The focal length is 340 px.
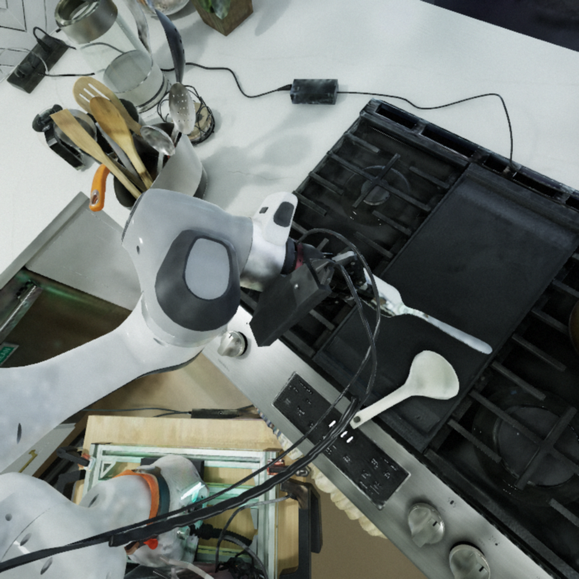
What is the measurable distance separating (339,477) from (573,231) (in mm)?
596

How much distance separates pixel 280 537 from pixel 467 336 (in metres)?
0.594

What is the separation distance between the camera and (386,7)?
2.917ft

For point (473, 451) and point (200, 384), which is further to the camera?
point (200, 384)

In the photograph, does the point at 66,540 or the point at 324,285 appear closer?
the point at 324,285

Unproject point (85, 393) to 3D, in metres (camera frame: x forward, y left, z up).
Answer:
(0.342, 0.204, -0.104)

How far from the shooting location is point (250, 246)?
40.5 centimetres

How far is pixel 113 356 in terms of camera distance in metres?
0.375

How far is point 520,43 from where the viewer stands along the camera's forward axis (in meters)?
0.770

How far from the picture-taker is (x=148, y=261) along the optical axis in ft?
1.120

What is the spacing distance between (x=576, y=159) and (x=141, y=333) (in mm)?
830

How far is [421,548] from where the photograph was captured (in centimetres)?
54.5

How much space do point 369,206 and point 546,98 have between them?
1.407 feet

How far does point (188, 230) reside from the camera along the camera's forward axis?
35.7 centimetres

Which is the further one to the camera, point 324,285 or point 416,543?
point 416,543

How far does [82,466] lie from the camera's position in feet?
2.769

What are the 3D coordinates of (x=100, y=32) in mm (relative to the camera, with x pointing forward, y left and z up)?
(775, 427, 581)
